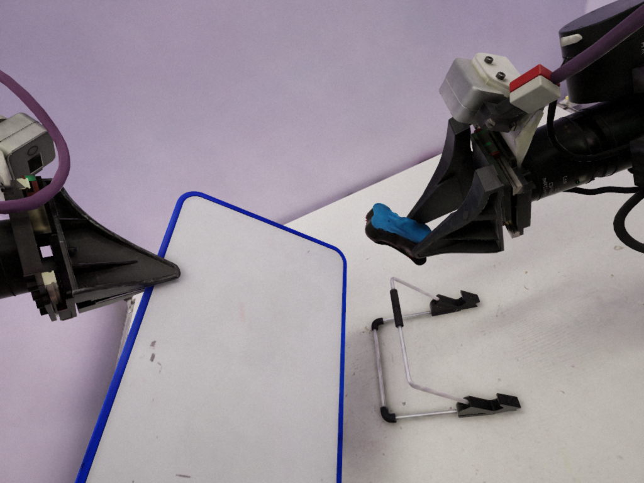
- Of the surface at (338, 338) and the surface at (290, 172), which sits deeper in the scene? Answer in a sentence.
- The surface at (290, 172), it's more distant.
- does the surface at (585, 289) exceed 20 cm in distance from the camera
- yep
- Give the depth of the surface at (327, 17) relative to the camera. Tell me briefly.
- Depth: 56.6 cm.
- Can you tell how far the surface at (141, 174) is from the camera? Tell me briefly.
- About 67.6 cm from the camera.
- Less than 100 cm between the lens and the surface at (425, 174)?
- yep
